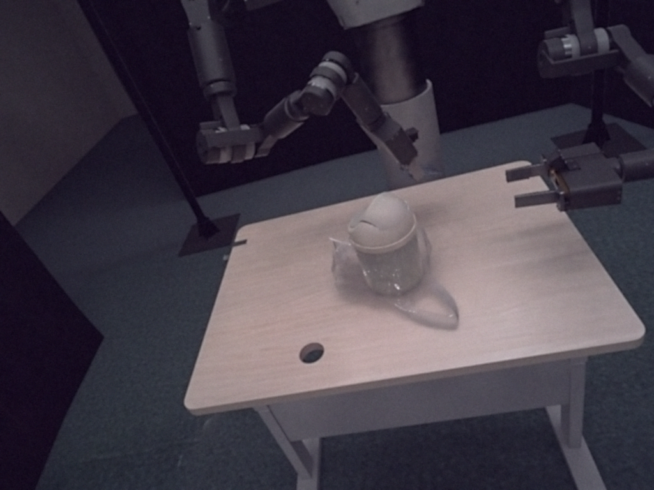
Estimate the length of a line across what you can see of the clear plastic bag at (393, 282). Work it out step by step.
Actual span ≈ 19.1 cm
Edges: (339, 292), (433, 276)
Span in the image = √((433 − 339)² + (292 − 276)²) = 95 px
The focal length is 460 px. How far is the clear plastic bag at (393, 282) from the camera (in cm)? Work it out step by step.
Depth = focal length × actual span ÷ span in the image = 460 × 19.1 ÷ 95 = 92.5 cm
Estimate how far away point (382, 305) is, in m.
0.928
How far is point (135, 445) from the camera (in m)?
1.642
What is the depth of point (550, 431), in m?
1.270
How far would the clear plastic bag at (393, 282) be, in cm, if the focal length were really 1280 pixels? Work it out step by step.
Depth = focal length × actual span ÷ span in the image = 1280 × 19.1 ÷ 95 = 257.3 cm
